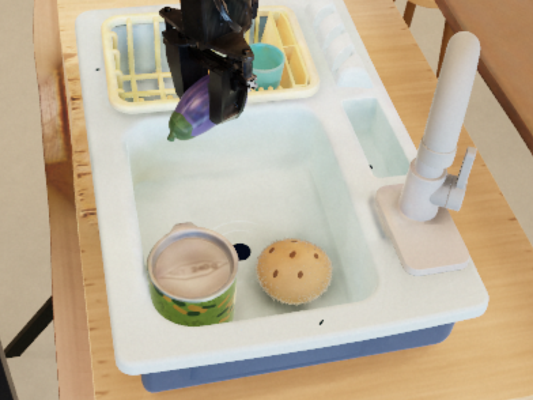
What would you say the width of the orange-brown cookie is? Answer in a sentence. From the image, the width of the orange-brown cookie is estimated at 0.058 metres.
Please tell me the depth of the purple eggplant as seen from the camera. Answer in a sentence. The purple eggplant lies at roughly 0.622 metres from the camera.
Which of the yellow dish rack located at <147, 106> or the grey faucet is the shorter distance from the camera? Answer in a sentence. Between the yellow dish rack located at <147, 106> and the grey faucet, the one that comes first in depth is the grey faucet.
